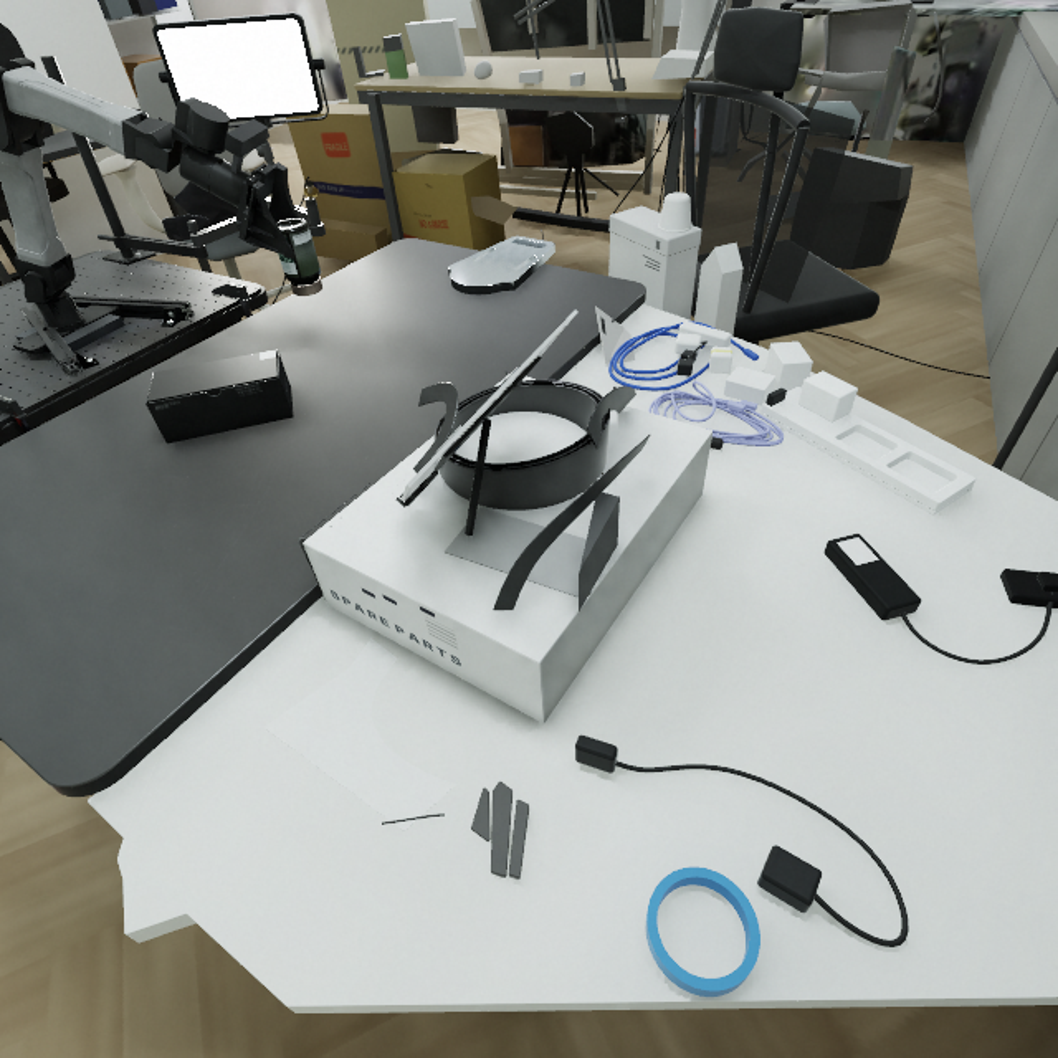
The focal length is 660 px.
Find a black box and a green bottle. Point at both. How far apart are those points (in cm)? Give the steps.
Black box: pixel (202, 412), depth ≈ 104.2 cm
Green bottle: pixel (295, 232), depth ≈ 111.5 cm
Difference across the image ≈ 33.9 cm
Depth difference = 111.5 − 104.2 = 7.3 cm
Straight-line distance = √(difference across the image² + depth difference²) = √(33.9² + 7.3²) = 34.7 cm
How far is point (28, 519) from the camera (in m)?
0.939
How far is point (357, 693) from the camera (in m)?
0.725
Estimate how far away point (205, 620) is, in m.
0.784
